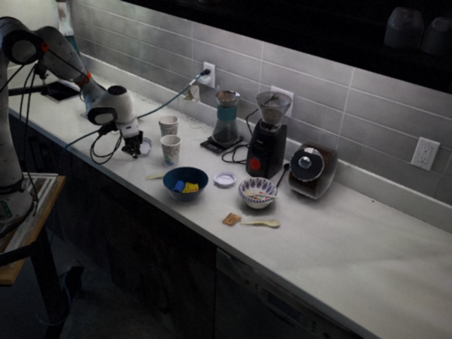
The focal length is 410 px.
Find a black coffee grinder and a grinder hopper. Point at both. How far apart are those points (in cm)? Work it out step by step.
Black coffee grinder: pixel (263, 135), depth ≈ 164.0 cm
Grinder hopper: pixel (281, 101), depth ≈ 157.5 cm
Gap in the image plane ≈ 13.8 cm
Depth gap = 164.0 − 157.5 = 6.5 cm
Distance = √(gap in the image plane² + depth gap²) = √(13.8² + 6.5²) = 15.3 cm
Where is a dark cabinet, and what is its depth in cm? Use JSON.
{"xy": [76, 222], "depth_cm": 224.5}
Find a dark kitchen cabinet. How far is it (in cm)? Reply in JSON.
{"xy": [188, 321], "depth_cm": 186.6}
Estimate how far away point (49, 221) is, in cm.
252.1
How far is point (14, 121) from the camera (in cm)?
221.1
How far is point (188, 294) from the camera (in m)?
1.758
